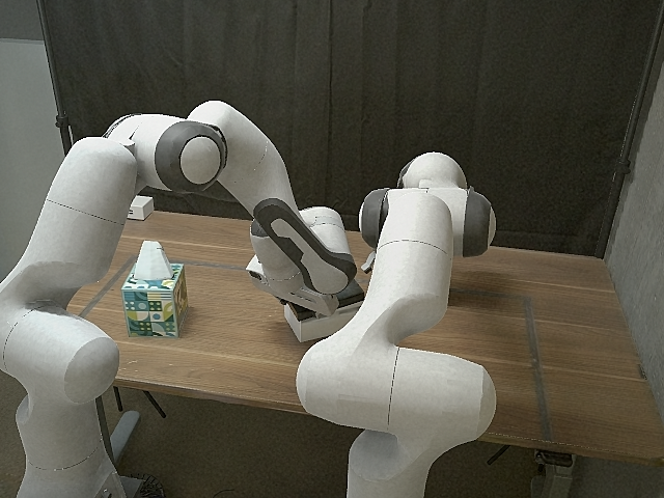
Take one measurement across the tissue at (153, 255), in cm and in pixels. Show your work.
Actual size ~ 8.3 cm
Edge pixels: (153, 241), (153, 279)
Size in the image = 279 - 241 = 38 px
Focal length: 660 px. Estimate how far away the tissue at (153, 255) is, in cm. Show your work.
Distance = focal length * actual size / size in the image = 660 * 8.3 / 38 = 144.2 cm
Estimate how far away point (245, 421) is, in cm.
246.4
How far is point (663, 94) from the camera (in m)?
1.546
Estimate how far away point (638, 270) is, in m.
1.561
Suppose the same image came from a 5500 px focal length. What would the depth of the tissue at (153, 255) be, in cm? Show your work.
Distance = focal length * actual size / size in the image = 5500 * 8.3 / 38 = 1201.3 cm
